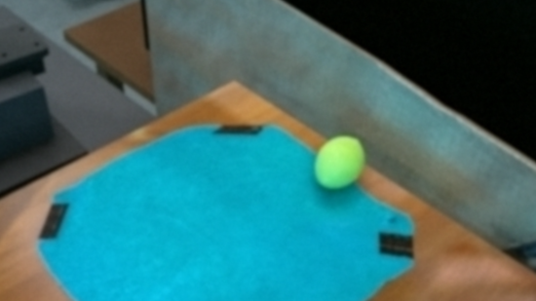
Q1. What is the direct line distance between the green lemon at 345,163 and the blue cloth at 163,211 (centimetres)? Format: JSON
A1. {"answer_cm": 19.1}

Q2. Set the gripper width for the green lemon: how wide is it (centimetres)? Format: JSON
A2. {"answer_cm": 4.9}

Q3. How far off is the blue cloth from whoever took this picture (centimetres)? Format: JSON
A3. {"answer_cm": 74.4}

